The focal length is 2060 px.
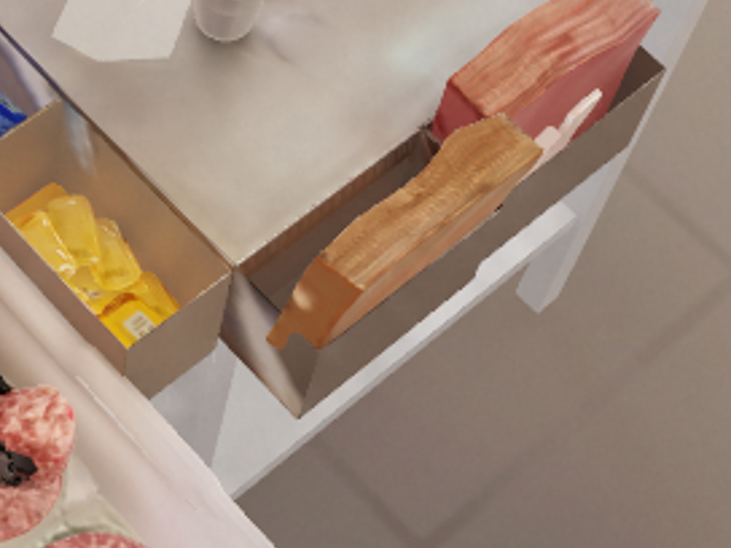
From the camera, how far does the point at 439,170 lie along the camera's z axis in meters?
1.51

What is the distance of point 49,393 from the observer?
1.49m

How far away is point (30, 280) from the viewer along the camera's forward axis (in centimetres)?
160.1

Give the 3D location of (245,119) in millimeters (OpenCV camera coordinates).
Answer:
(-95, -123, 1640)

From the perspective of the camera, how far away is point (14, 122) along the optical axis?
1.66 m

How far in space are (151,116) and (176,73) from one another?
46 millimetres

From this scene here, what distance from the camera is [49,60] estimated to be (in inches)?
64.46

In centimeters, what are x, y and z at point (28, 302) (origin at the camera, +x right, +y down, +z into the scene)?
(-26.3, 2.3, 160.0)

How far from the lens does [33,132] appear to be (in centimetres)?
163.2

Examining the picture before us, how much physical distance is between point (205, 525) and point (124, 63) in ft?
1.23

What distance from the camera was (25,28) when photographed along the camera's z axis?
5.408 ft

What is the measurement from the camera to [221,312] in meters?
1.63

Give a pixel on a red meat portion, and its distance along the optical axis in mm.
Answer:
[36,433], 1469 mm
